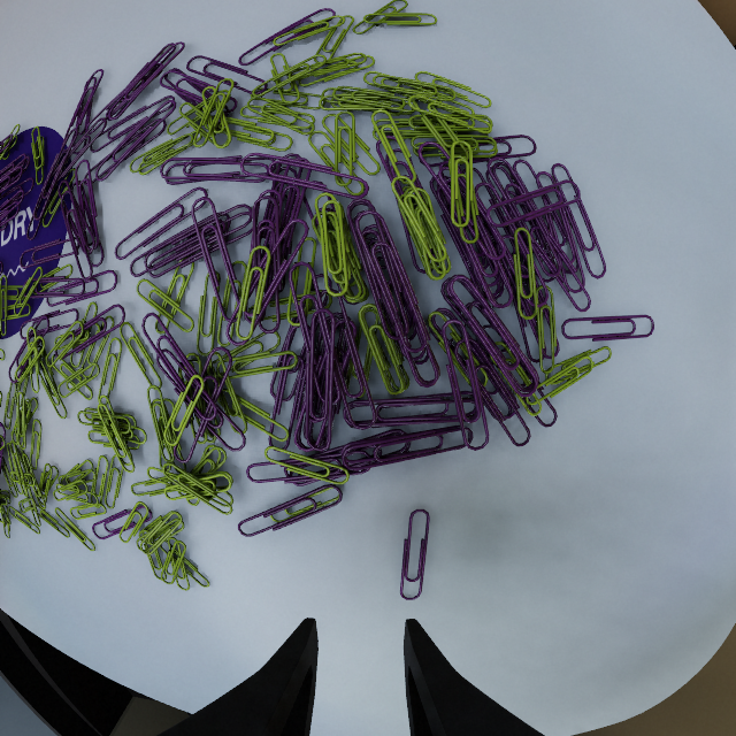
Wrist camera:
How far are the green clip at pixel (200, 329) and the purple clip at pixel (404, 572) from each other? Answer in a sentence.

In the real scene, the green clip at pixel (200, 329) and the purple clip at pixel (404, 572) are separated by 5.1 inches, point to point.

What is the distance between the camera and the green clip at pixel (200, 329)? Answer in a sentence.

The green clip at pixel (200, 329) has a depth from the camera of 5.2 inches.

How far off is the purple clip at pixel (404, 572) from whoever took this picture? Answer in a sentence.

From the viewpoint of this photo, the purple clip at pixel (404, 572) is 5.7 inches away.

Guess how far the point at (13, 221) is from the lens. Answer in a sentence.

The distance between the lens and the point at (13, 221) is 5.1 inches.

